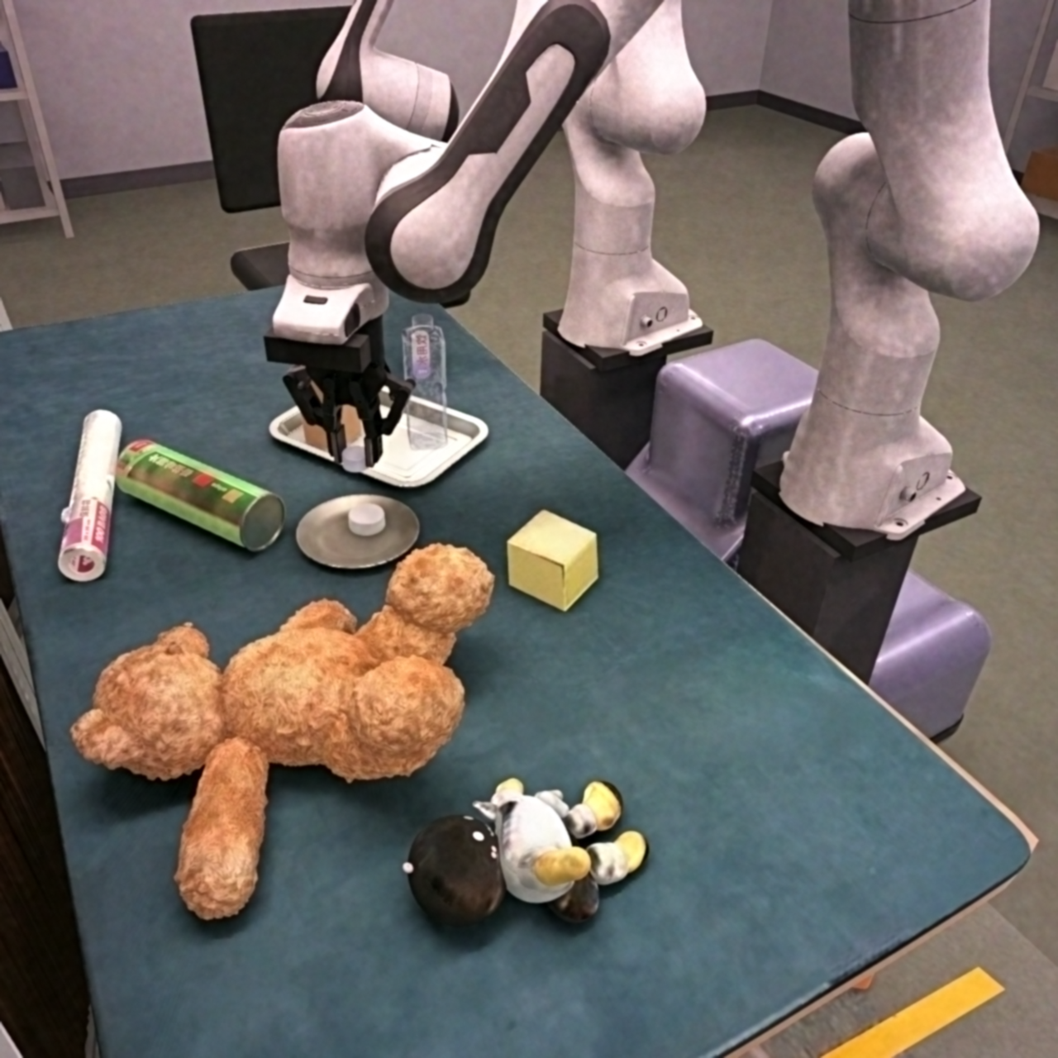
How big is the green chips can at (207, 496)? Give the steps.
Real size ≈ 20.4 cm
Opposite edges: (120, 455), (280, 530)
Size in the image = sqrt((280 - 120)^2 + (530 - 455)^2) = 177 px
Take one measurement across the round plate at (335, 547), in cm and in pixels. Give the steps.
Real size ≈ 13.3 cm
Opposite edges: (296, 531), (419, 531)
Size in the image = 419 - 296 = 123 px
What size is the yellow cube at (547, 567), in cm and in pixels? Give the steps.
Real size ≈ 8.5 cm
Opposite edges: (534, 596), (570, 522)
Size in the image = sqrt((570 - 534)^2 + (596 - 522)^2) = 82 px
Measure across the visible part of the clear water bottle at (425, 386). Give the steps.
Real size ≈ 16.8 cm
Opposite edges: (422, 313), (429, 448)
Size in the image = sqrt((429 - 422)^2 + (448 - 313)^2) = 135 px
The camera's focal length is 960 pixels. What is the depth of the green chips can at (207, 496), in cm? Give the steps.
Distance from the camera = focal length * real size / size in the image = 960 * 20.4 / 177 = 110.6 cm
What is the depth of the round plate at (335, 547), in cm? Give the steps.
Distance from the camera = focal length * real size / size in the image = 960 * 13.3 / 123 = 103.8 cm
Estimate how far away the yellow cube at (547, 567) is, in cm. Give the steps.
Distance from the camera = focal length * real size / size in the image = 960 * 8.5 / 82 = 99.5 cm
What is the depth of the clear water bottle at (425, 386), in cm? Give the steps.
Distance from the camera = focal length * real size / size in the image = 960 * 16.8 / 135 = 119.5 cm
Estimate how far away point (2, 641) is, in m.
1.163
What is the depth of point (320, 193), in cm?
80.1
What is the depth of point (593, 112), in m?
1.243
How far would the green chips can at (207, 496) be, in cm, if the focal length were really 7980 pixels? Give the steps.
Distance from the camera = focal length * real size / size in the image = 7980 * 20.4 / 177 = 919.7 cm
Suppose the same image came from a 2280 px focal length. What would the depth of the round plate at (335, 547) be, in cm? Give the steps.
Distance from the camera = focal length * real size / size in the image = 2280 * 13.3 / 123 = 246.5 cm
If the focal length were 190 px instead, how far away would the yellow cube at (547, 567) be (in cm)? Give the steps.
Distance from the camera = focal length * real size / size in the image = 190 * 8.5 / 82 = 19.7 cm
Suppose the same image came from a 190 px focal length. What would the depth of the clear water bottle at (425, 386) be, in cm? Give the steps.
Distance from the camera = focal length * real size / size in the image = 190 * 16.8 / 135 = 23.6 cm
